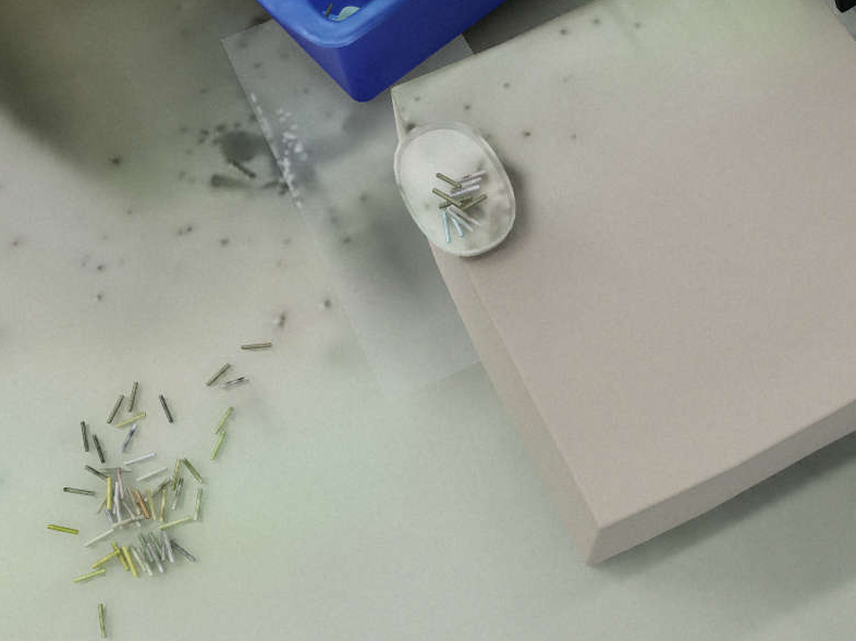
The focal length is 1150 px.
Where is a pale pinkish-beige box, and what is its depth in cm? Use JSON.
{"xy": [663, 142], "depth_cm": 34.8}
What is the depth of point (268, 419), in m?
0.38
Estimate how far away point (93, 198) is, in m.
0.42
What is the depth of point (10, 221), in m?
0.41
